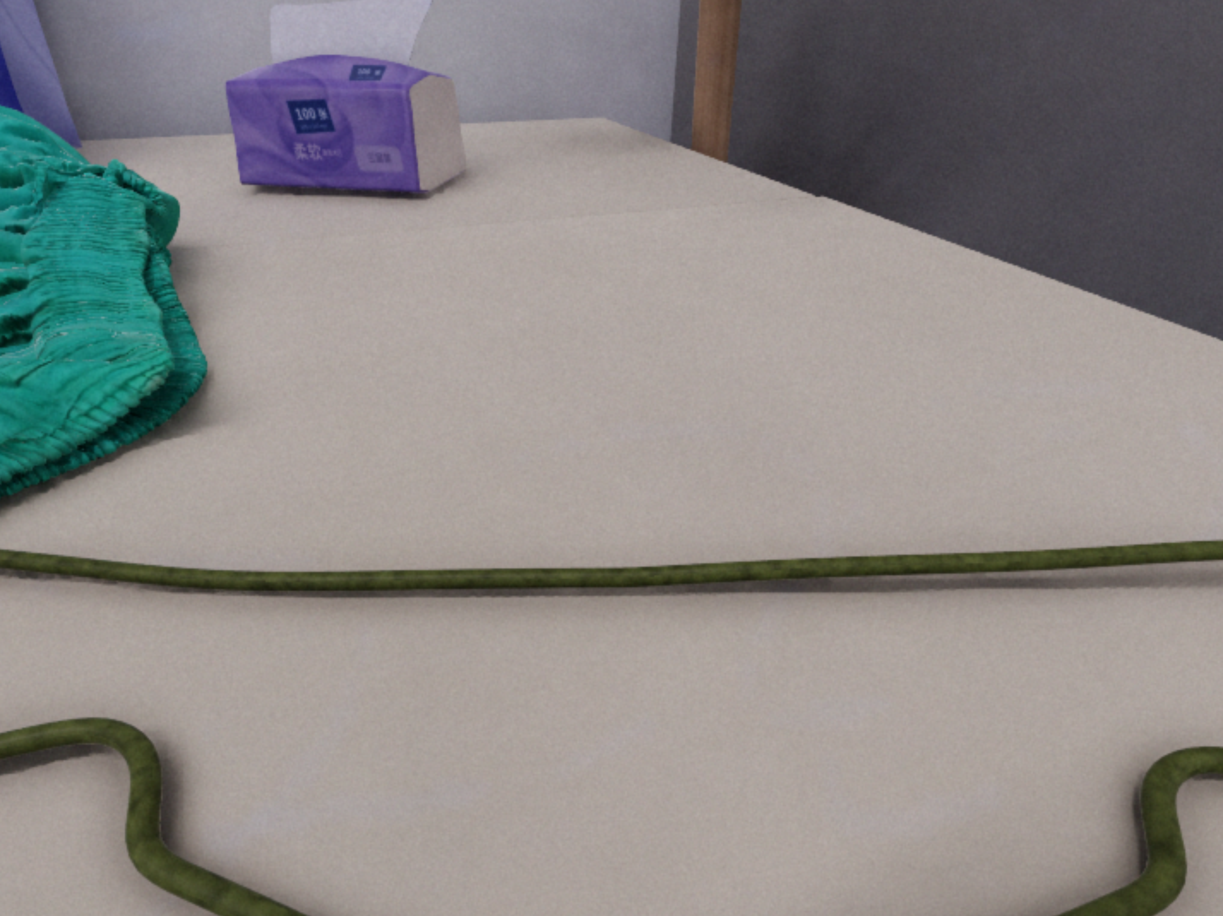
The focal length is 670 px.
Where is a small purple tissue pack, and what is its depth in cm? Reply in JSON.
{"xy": [304, 136], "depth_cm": 40.4}
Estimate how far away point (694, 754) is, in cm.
10.9
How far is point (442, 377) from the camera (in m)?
0.218
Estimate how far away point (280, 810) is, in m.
0.101
